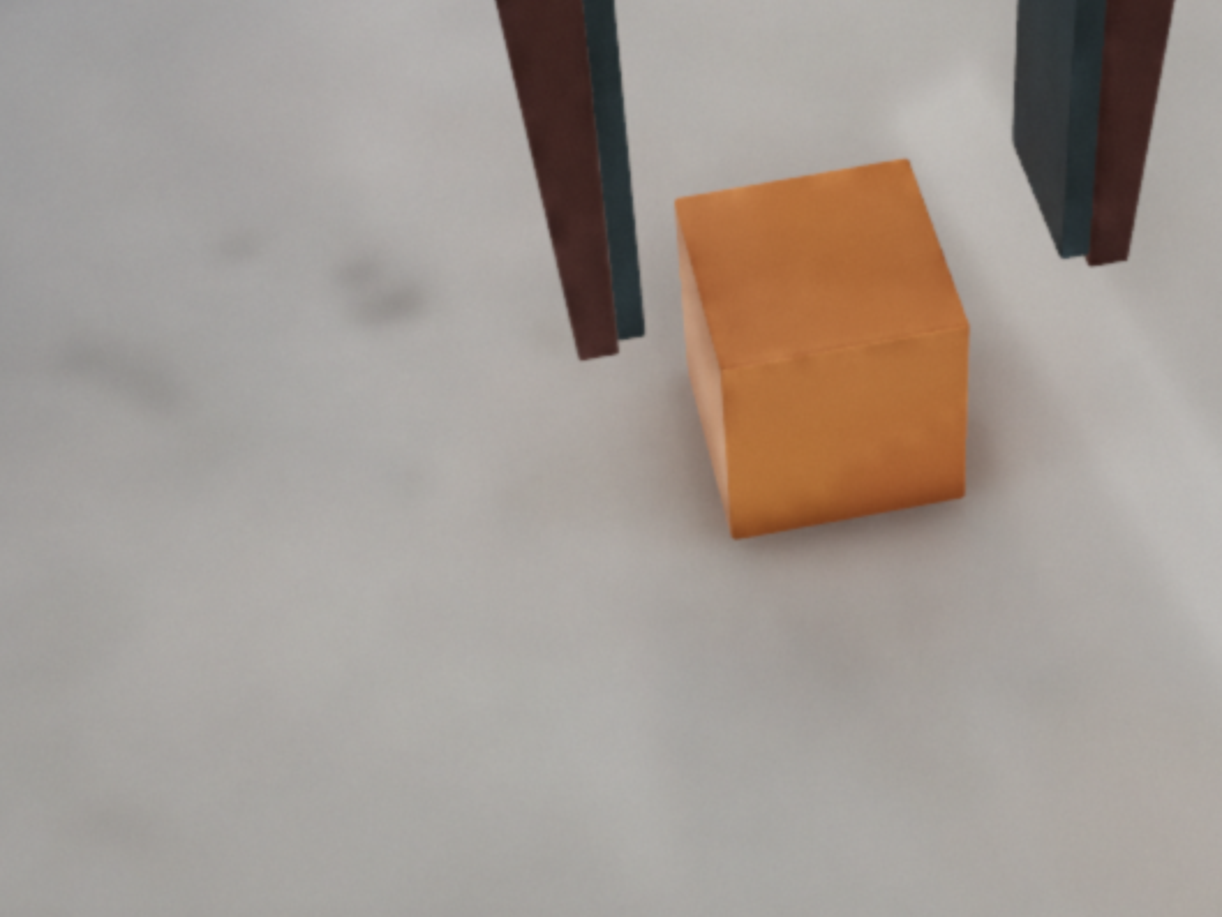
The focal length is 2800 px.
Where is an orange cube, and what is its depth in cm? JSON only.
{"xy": [805, 430], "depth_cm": 30.9}
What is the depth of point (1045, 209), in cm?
30.3
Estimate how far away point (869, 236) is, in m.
0.313
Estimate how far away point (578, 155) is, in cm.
27.5
